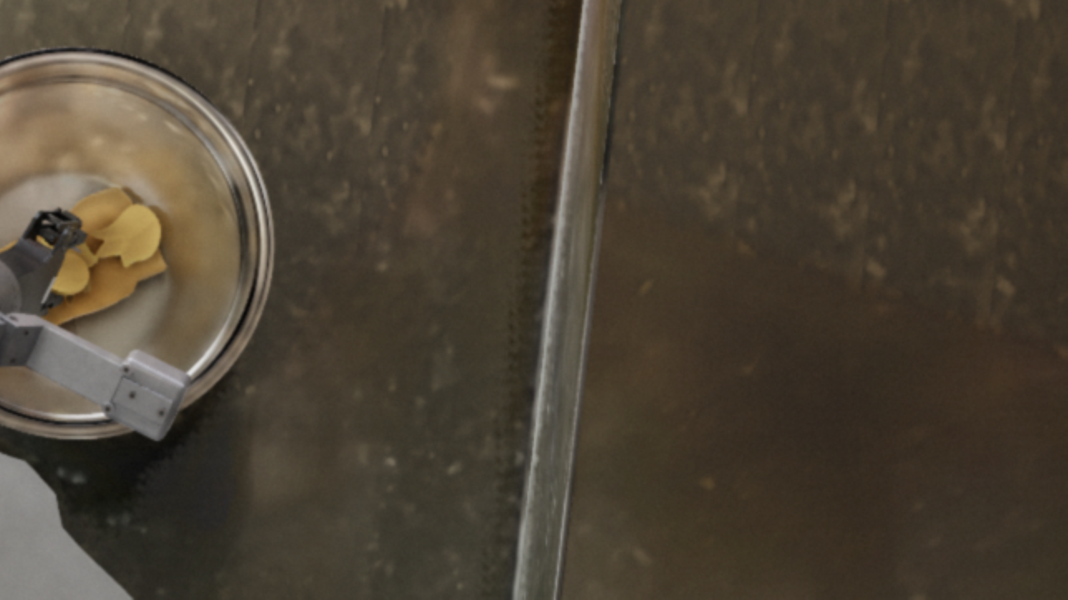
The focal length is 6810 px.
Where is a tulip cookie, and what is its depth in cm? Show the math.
Position in the image: (141, 232)
Edges: (103, 256), (157, 219)
Span in pixels = √((157 - 103)² + (256 - 219)²) = 65 px
Actual span ≈ 4.4 cm
Depth = focal length × actual span / span in pixels = 6810 × 4.4 / 65 = 461.0 cm
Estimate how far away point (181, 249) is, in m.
4.536
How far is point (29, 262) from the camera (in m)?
4.390
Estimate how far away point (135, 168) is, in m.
4.540
